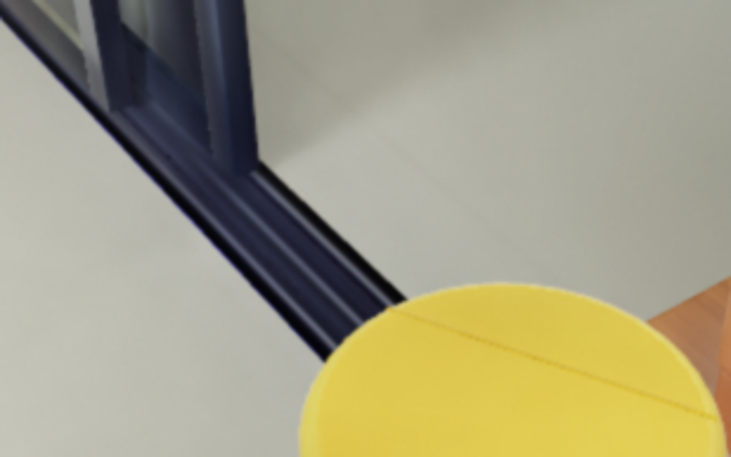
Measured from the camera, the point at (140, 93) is 1.99 metres away.
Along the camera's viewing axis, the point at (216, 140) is 1.82 metres out.
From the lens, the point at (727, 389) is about 0.34 metres away.
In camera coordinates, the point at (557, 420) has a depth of 0.20 metres.
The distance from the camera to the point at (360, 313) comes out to 1.62 metres.
